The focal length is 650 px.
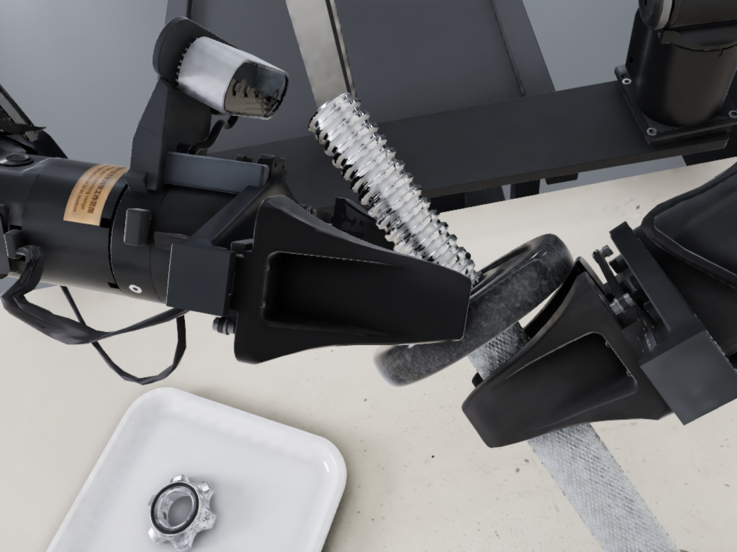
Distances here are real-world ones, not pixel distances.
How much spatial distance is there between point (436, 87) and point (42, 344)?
46.9 cm

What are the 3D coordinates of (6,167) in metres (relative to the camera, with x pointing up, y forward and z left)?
(0.047, 0.279, 0.156)

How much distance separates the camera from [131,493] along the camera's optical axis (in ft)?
1.665

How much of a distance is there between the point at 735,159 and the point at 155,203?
542 millimetres

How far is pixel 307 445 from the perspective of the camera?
1.637 ft

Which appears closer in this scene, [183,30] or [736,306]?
[736,306]

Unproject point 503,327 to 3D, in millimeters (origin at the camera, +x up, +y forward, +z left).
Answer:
(-18, 225, -47)

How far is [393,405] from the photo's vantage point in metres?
0.517

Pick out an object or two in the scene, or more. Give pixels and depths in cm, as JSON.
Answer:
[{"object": "silver dumbbell bar", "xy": [357, 137], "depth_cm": 25.9}, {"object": "silver star nut", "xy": [161, 507], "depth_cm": 48.5}]

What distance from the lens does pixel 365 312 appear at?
0.216 metres

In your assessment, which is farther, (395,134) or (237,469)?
(395,134)

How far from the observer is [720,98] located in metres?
0.541

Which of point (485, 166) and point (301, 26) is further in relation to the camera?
point (485, 166)

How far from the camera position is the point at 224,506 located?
0.491m

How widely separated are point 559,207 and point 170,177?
419 millimetres

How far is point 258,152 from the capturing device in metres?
0.647

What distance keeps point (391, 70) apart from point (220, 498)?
47.5 centimetres

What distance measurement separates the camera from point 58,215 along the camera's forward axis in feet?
0.864
